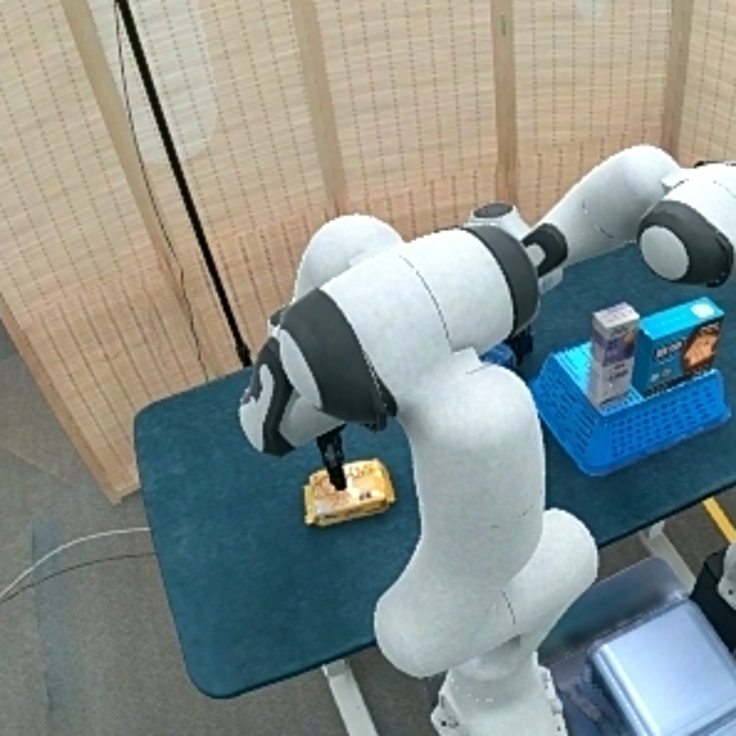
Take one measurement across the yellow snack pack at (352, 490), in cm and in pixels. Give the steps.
True size ≈ 15.3 cm
Endpoints: (305, 502), (388, 482)
Apparent size = √((388 - 305)² + (502 - 482)²) = 85 px
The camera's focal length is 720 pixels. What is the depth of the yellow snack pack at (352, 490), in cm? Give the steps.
Depth = focal length · true size / apparent size = 720 · 15.3 / 85 = 129.6 cm
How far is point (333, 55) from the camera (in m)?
1.59
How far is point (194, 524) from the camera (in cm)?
126.8
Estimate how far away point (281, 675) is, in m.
1.07
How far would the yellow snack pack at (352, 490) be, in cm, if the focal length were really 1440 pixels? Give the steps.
Depth = focal length · true size / apparent size = 1440 · 15.3 / 85 = 259.2 cm
